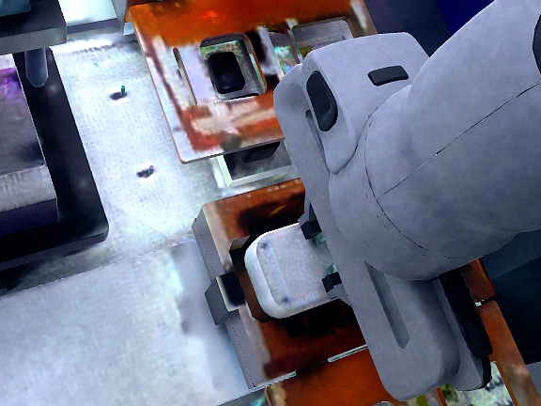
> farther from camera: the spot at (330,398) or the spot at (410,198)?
spot at (330,398)
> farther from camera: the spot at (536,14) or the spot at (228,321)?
spot at (228,321)
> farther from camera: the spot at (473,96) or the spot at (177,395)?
spot at (177,395)
